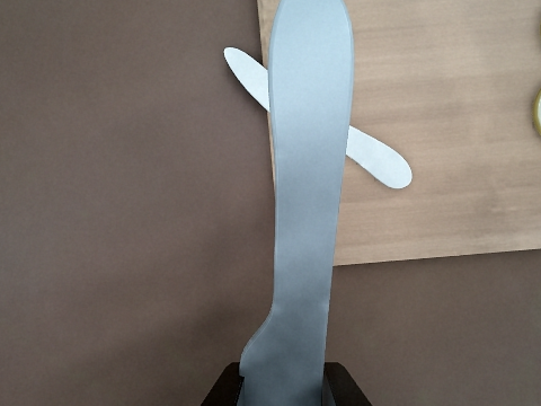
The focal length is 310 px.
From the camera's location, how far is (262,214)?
26.8 centimetres

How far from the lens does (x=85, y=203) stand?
274 millimetres

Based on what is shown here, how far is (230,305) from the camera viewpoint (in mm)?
277

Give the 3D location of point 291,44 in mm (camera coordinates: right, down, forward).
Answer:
(6, -45, 86)

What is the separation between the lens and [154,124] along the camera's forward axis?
0.26 metres

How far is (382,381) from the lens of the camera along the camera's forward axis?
277 millimetres

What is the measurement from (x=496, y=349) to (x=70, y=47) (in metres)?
0.45

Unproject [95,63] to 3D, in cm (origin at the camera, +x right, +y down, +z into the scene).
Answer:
(-14.6, -11.7, 26.2)

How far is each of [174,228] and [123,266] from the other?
0.06m

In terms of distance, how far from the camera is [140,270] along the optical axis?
0.28 m

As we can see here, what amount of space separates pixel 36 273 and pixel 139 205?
0.11 m

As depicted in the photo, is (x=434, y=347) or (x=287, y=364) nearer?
(x=287, y=364)

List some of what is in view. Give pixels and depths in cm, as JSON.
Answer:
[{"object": "grey knife", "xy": [306, 140], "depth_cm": 8.9}, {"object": "white knife", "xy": [362, 148], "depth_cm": 24.0}]

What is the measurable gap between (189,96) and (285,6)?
193 mm

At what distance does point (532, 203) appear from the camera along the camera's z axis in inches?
9.51

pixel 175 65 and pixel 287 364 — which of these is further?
pixel 175 65

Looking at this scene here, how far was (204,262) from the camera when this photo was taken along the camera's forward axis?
274 millimetres

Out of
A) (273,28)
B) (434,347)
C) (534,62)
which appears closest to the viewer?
(273,28)
